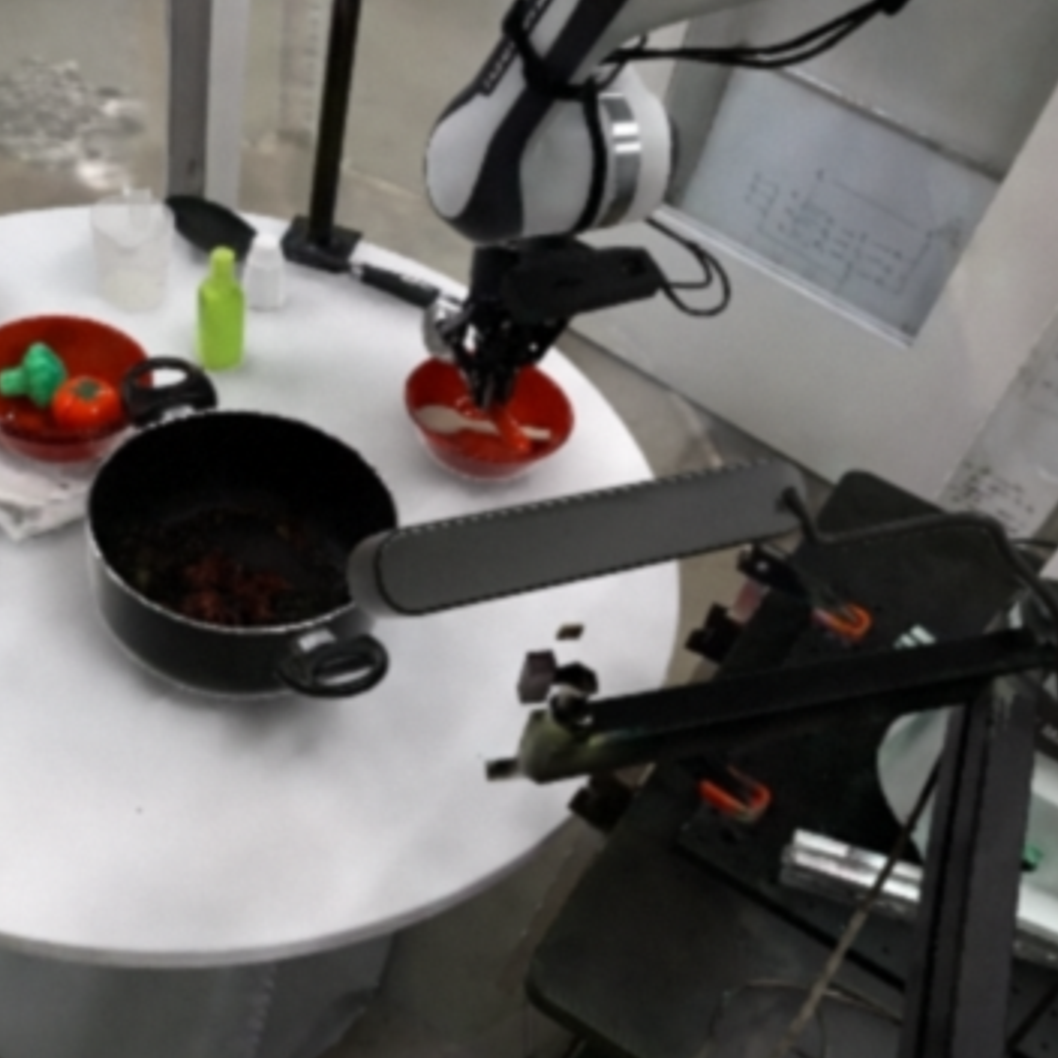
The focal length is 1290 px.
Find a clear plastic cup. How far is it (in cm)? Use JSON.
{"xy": [136, 281], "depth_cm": 128.7}
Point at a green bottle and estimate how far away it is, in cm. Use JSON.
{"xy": [226, 299], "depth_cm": 121.7}
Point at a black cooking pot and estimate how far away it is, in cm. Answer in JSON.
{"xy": [302, 461], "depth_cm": 111.4}
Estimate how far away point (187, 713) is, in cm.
100.8
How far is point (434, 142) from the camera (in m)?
0.891
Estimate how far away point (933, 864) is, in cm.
55.2
